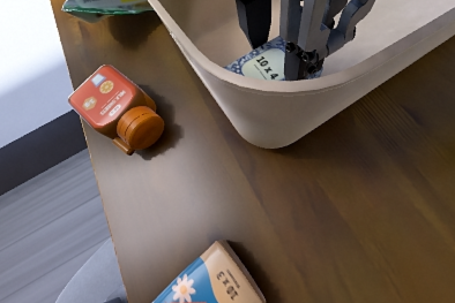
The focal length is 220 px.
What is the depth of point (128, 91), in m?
0.191
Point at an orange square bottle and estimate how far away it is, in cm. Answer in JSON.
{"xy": [94, 100], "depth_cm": 19.3}
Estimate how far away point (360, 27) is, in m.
0.226
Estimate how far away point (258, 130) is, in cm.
13.7
